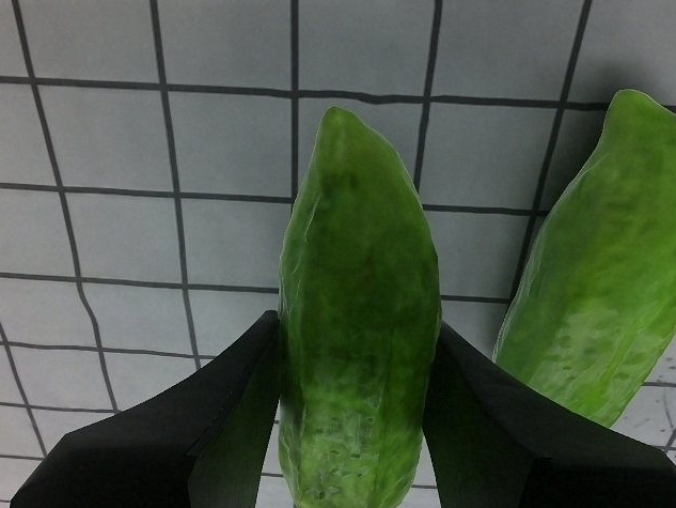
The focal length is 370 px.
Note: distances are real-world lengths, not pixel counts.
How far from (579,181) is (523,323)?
51 mm

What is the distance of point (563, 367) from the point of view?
0.400 feet

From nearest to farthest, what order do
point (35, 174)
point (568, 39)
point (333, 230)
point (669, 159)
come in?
point (333, 230), point (669, 159), point (568, 39), point (35, 174)

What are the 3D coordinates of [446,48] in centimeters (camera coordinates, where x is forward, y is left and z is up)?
(12.6, -3.7, 6.9)

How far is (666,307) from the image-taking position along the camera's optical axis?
11.0cm

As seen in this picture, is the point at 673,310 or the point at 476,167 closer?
the point at 673,310

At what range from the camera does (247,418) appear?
0.254ft

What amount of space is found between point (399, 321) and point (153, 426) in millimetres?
51

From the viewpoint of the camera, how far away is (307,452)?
97 millimetres

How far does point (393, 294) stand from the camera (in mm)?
80

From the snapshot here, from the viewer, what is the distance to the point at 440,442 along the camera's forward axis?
9.1 centimetres

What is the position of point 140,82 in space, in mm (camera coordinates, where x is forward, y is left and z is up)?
(133, 71, 61)

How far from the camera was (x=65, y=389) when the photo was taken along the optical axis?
0.189m

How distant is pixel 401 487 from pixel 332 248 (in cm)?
7.8

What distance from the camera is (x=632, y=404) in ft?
0.583

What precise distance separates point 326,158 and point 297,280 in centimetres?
2.8
